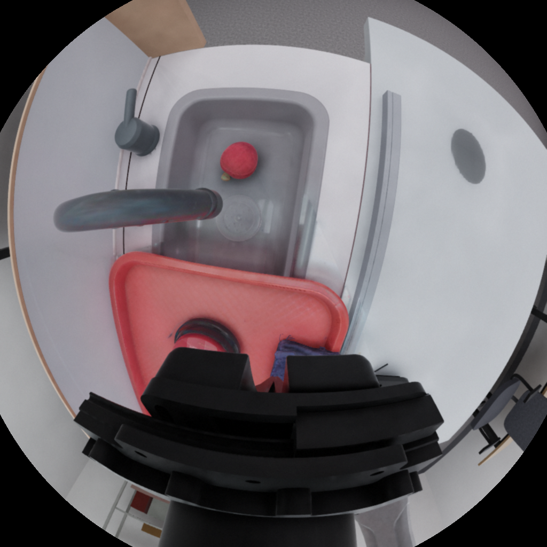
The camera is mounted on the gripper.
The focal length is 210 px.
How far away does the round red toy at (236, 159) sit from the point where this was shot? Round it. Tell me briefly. Close to 21 cm.
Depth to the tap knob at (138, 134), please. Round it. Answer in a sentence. The tap knob at (138, 134) sits about 15 cm away.
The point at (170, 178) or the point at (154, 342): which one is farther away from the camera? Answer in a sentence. The point at (154, 342) is the farther one.
